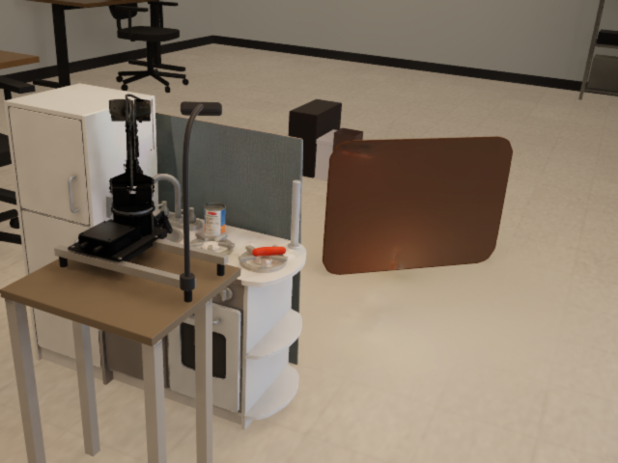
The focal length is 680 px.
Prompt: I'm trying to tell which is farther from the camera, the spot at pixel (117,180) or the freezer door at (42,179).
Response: freezer door at (42,179)

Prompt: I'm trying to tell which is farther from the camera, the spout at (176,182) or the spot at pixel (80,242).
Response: spout at (176,182)

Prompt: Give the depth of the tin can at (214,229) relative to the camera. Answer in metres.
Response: 2.05

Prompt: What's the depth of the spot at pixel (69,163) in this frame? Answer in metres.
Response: 1.90

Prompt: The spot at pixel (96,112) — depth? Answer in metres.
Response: 1.86

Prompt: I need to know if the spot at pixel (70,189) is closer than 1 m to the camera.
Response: Nope.

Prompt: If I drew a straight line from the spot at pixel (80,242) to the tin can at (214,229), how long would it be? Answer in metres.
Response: 0.56

